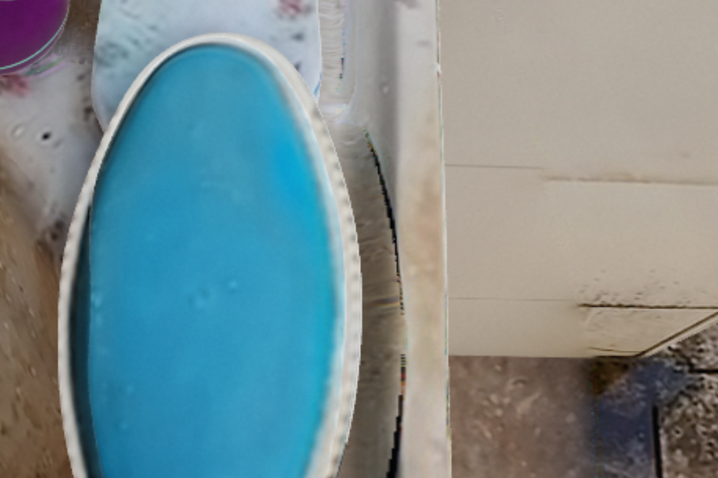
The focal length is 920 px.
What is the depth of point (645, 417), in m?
1.122
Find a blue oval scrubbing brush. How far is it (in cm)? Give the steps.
Location: (177, 312)
Endpoints: (58, 333), (360, 333)
Size in the image = 360 − 58 = 302 px
Physical size ≈ 6.4 cm
Depth = focal length × physical size ÷ size in the image = 920 × 6.4 ÷ 302 = 19.5 cm
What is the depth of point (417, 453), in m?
0.219
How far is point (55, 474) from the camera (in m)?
0.349
